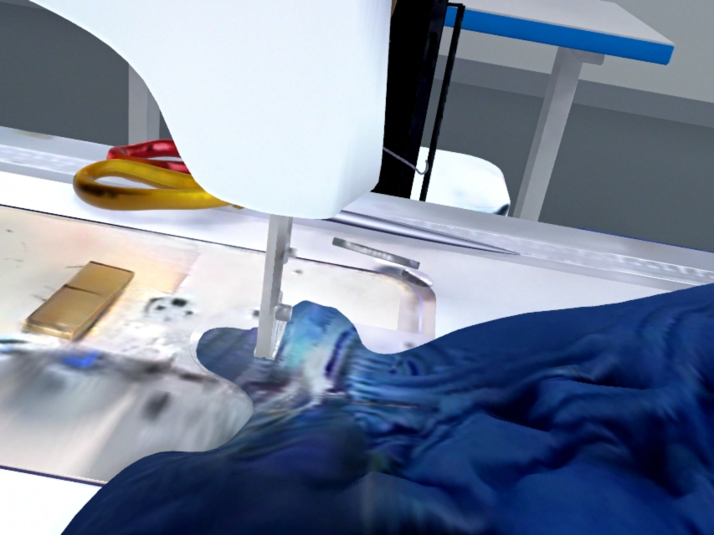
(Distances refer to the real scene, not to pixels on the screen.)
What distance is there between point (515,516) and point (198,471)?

10.0cm

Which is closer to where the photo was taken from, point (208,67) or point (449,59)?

point (208,67)

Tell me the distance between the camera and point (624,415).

28.2cm

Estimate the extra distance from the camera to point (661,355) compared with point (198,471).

8.6cm

